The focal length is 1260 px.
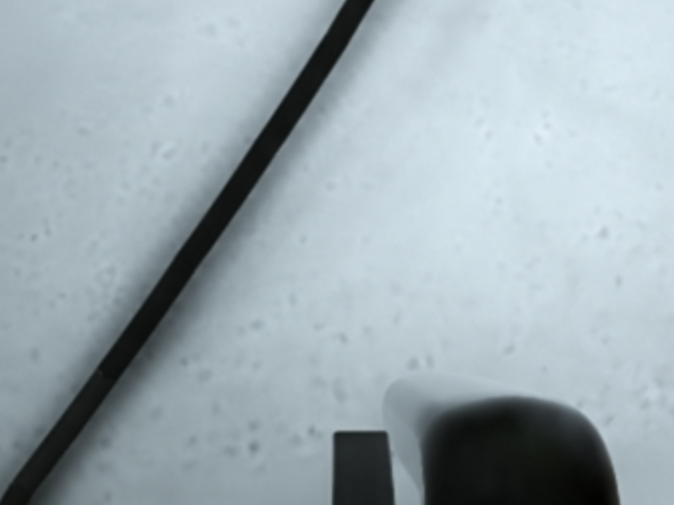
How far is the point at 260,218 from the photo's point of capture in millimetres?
345

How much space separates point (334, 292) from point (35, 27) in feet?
0.365

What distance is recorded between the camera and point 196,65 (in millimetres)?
352

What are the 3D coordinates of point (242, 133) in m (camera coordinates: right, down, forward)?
(-0.026, -0.033, 0.349)

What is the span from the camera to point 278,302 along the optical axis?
0.341 meters

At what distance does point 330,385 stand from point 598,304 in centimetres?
7.6

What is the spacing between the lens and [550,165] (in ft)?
1.148

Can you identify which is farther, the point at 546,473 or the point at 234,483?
the point at 234,483

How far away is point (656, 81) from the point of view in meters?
0.355

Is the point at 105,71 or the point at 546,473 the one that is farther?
the point at 105,71

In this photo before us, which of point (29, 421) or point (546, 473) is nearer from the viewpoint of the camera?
point (546, 473)

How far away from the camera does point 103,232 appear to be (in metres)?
0.343

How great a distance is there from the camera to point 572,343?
34.2 centimetres

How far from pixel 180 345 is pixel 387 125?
0.272ft

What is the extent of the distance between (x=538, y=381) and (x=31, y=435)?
0.136 metres

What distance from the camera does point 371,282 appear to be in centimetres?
34.3

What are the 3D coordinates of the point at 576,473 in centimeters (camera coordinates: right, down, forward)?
(3.3, 3.1, 17.4)

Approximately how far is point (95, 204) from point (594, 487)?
204mm

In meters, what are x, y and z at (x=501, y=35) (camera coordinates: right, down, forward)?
(0.047, -0.061, 0.356)

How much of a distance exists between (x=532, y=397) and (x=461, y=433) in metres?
0.015

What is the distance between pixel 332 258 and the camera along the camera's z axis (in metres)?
0.344
